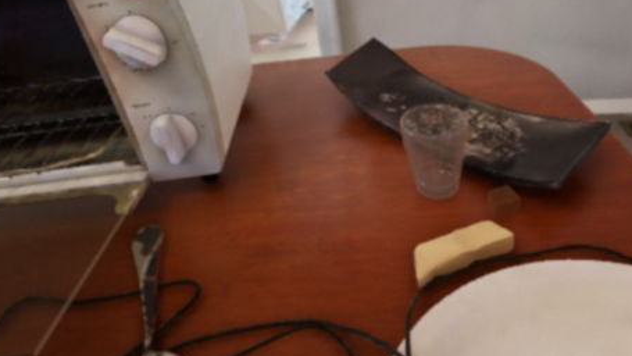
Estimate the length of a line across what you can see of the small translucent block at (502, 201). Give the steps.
Real span ≈ 2.4 cm
Edges: (487, 207), (519, 196)
Span in the image = √((519 - 487)² + (207 - 196)²) = 34 px
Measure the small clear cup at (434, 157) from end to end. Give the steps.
Real span ≈ 7.7 cm
Edges: (434, 104), (434, 200)
Span in the image = 200 - 104 = 96 px
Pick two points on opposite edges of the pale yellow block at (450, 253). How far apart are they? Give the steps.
Real span ≈ 6.7 cm
Edges: (415, 268), (507, 230)
Span in the image = √((507 - 415)² + (268 - 230)²) = 100 px
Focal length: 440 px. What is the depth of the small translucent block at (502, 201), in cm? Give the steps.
Distance from the camera = focal length · real span / span in the image = 440 · 2.4 / 34 = 31.1 cm
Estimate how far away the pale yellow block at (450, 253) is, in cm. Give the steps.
Distance from the camera = focal length · real span / span in the image = 440 · 6.7 / 100 = 29.5 cm
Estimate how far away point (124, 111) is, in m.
0.35
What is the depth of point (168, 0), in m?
0.30
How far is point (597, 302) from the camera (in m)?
0.24
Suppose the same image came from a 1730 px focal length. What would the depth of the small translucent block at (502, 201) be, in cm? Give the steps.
Distance from the camera = focal length · real span / span in the image = 1730 · 2.4 / 34 = 122.1 cm
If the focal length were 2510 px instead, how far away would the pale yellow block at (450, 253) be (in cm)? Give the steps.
Distance from the camera = focal length · real span / span in the image = 2510 · 6.7 / 100 = 168.2 cm
